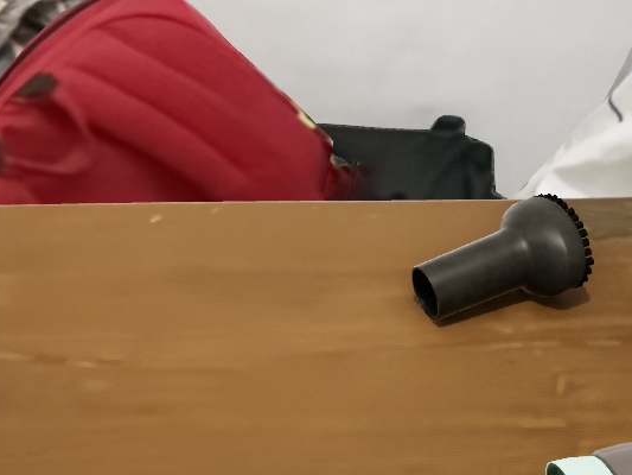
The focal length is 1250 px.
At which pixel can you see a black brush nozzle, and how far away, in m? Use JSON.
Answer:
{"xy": [527, 261], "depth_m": 0.683}

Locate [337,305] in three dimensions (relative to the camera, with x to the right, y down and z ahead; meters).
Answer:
(0.012, 0.038, 0.701)

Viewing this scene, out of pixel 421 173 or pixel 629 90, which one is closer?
pixel 629 90

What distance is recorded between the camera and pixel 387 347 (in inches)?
26.43

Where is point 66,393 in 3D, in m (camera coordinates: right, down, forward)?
(-0.128, 0.080, 0.643)

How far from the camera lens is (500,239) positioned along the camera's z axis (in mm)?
687

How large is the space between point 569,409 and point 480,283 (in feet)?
0.283

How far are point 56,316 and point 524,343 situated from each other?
259mm

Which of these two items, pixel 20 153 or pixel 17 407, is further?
pixel 20 153

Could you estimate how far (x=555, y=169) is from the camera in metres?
1.038

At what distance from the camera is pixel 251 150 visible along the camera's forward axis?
3.336 feet

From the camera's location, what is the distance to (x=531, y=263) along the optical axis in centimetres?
68.3

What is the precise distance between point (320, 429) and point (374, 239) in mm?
168

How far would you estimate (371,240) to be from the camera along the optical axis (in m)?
0.754

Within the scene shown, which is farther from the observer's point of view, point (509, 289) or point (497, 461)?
point (509, 289)

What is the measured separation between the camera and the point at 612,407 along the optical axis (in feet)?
2.071

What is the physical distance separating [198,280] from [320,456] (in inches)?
6.26

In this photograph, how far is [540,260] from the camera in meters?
0.681
